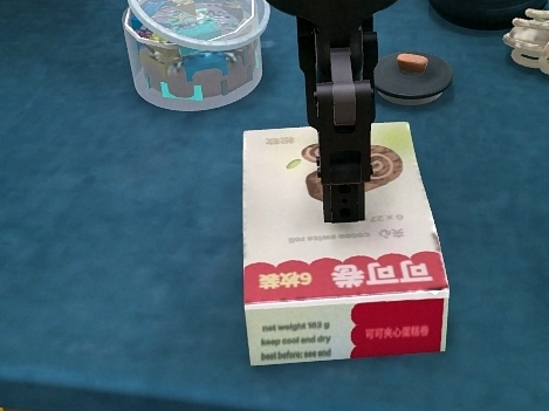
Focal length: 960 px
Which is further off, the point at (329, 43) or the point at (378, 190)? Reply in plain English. Probably the point at (378, 190).
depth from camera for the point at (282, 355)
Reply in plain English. The camera is 494 mm from the point at (282, 355).
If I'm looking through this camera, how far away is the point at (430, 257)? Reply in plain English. Around 489 mm.
